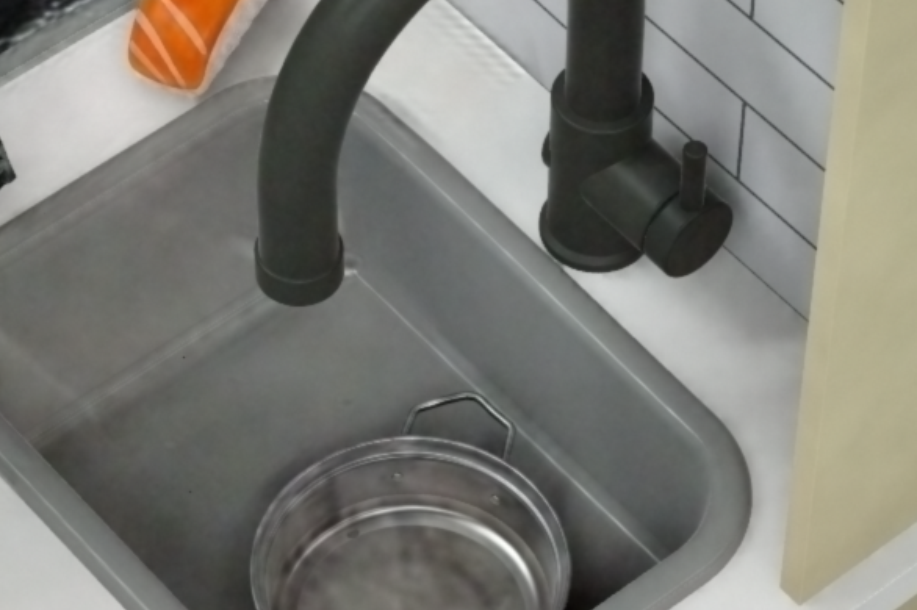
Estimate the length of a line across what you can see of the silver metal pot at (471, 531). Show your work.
True size ≈ 8.7 cm
Opposite edges: (272, 502), (549, 502)
Apparent size = 549 − 272 = 277 px
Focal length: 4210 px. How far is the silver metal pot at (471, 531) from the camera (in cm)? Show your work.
Distance = focal length × true size ÷ apparent size = 4210 × 8.7 ÷ 277 = 132.2 cm
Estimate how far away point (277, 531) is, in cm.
132.0
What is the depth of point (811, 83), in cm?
124.8
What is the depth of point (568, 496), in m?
1.36
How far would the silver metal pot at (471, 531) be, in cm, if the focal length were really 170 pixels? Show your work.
Distance = focal length × true size ÷ apparent size = 170 × 8.7 ÷ 277 = 5.3 cm
